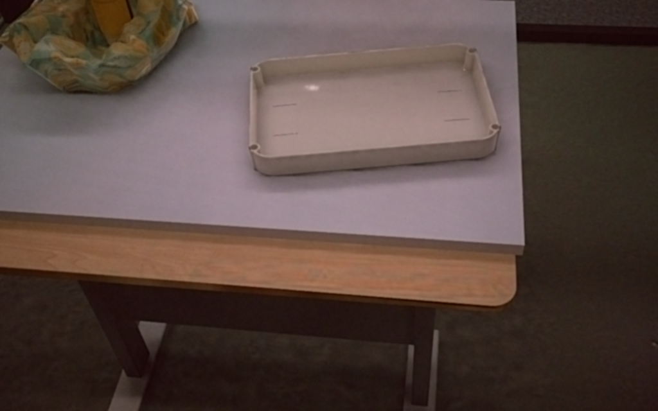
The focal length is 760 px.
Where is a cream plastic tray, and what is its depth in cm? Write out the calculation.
Position in the image: (387, 108)
Edge pixels: (250, 119), (491, 98)
Apparent span = sqrt((491 - 250)^2 + (119 - 98)^2) = 242 px
True span ≈ 32.8 cm
Depth = focal length * true span / apparent span = 760 * 32.8 / 242 = 103.0 cm
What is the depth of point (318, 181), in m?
0.963
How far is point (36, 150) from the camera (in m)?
1.034
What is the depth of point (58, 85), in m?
1.098
